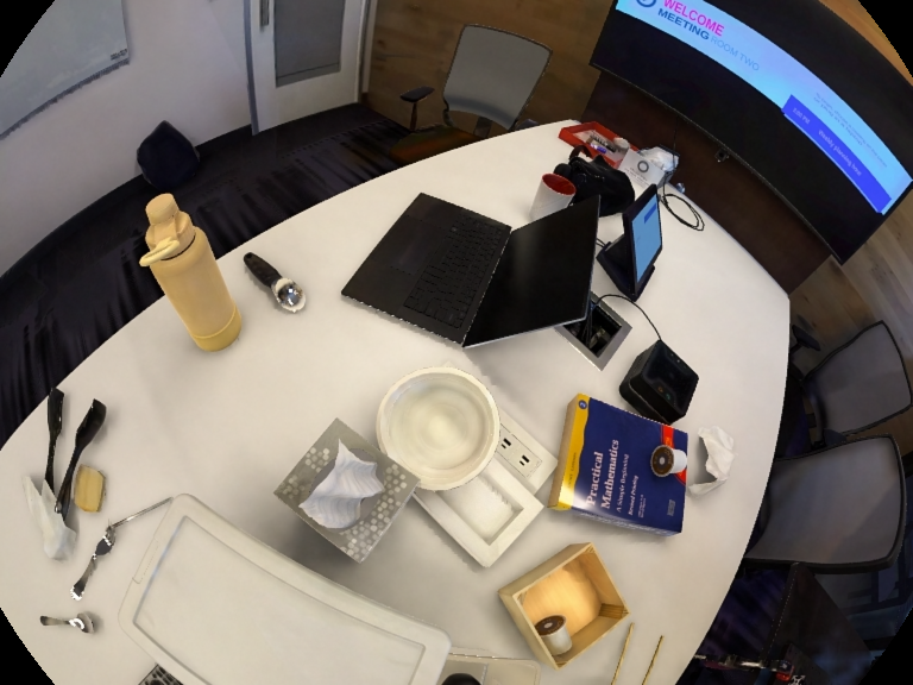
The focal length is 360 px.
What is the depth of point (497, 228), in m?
0.765
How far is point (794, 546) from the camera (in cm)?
49.1
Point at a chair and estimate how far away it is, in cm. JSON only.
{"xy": [505, 95], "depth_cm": 141.7}
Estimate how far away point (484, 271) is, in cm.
68.9
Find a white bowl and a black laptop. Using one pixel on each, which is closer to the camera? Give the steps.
White bowl: at (448, 426), depth ~ 48.8 cm
Black laptop: at (449, 240), depth ~ 71.3 cm
Comparison: 48.8 < 71.3
Closer to the camera: white bowl
